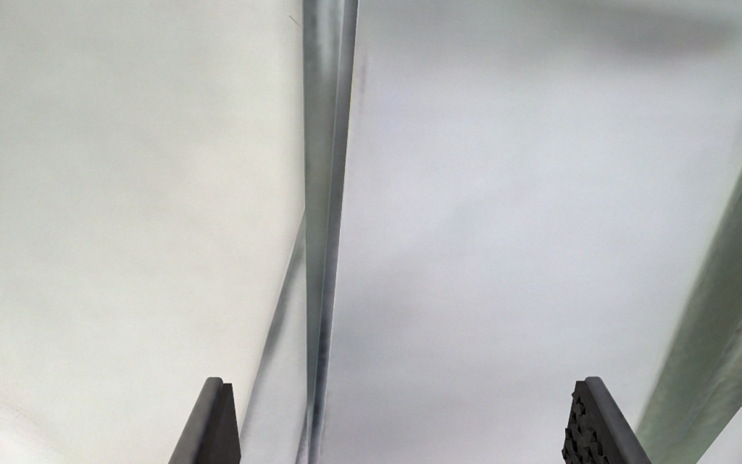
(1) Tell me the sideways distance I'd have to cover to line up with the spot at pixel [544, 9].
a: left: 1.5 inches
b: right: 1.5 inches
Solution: b
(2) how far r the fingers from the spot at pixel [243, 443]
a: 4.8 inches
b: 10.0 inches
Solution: a
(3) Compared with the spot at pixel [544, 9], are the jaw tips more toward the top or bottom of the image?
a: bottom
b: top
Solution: a
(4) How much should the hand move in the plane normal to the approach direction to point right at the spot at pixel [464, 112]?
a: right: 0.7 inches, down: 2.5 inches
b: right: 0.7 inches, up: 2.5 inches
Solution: b
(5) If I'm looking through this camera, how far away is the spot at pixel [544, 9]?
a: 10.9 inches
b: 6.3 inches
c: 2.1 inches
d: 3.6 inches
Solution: b
